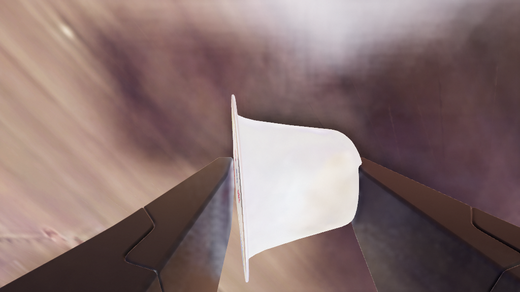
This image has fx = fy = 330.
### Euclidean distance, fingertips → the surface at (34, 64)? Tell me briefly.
About 10.2 cm straight-line.

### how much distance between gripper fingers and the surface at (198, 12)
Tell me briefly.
5.1 cm away.

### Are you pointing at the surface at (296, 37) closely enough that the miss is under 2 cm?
nope

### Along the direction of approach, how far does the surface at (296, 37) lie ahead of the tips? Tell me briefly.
1.6 cm ahead.

